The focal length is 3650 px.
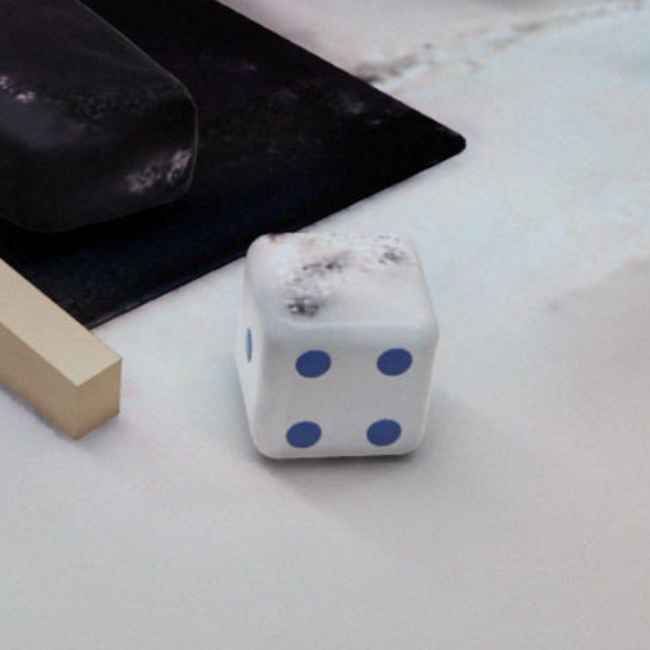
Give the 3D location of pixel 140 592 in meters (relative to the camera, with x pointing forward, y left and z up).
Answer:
(1.668, 0.084, -0.122)

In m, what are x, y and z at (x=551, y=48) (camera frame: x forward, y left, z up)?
(2.046, -0.127, 0.155)

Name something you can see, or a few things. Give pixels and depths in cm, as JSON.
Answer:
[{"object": "big die", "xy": [318, 304], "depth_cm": 170.4}, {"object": "tan rectangular block", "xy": [31, 341], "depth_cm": 174.6}, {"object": "black rounded block", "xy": [23, 63], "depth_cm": 185.6}]

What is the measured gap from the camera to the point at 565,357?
1828 mm

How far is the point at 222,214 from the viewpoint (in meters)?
1.90

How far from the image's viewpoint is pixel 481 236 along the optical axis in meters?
1.90

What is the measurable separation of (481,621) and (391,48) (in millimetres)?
464

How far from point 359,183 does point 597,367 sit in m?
0.18

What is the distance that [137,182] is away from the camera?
6.069 ft

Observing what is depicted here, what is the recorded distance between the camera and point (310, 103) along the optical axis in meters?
1.98

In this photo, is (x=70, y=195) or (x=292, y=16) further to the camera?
(x=292, y=16)

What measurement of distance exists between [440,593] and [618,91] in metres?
0.43

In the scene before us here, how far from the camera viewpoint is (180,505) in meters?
1.72

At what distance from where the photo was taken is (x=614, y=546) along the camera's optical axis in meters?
1.72

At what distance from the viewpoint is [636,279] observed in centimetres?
188.4

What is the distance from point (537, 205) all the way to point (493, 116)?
8.2 cm

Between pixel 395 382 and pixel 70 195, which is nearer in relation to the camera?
pixel 395 382

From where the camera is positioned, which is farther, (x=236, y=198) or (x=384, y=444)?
(x=236, y=198)
